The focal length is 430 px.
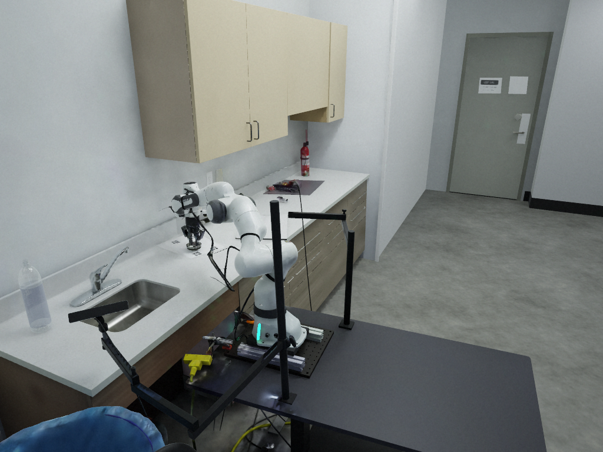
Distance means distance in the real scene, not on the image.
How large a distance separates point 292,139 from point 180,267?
2000 millimetres

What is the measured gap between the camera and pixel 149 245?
2.364 m

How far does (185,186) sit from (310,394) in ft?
3.944

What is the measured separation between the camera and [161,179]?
7.818ft

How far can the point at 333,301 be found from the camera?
351.9 cm

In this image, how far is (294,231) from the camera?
8.585 ft

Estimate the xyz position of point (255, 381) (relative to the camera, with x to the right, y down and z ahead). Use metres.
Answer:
(-0.172, 0.576, 1.593)

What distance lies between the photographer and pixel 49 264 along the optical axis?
1.842m

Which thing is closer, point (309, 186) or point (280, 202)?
point (280, 202)

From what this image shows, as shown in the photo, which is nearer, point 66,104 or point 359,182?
point 66,104

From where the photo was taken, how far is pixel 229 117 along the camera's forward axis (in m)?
2.291

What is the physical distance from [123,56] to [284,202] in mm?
1466

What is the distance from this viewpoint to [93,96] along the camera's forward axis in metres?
1.914

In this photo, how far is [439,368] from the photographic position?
1667mm

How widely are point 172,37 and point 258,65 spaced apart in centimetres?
62.8

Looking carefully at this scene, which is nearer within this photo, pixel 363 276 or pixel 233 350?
pixel 233 350

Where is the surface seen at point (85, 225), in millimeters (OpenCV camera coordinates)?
(-996, -1, 1980)

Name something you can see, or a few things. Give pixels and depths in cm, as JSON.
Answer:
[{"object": "faucet base plate", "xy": [80, 301], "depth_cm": 182.0}, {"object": "chrome faucet spout", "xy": [96, 286], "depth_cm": 188.2}, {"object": "clear water bottle", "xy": [29, 282], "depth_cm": 155.2}]
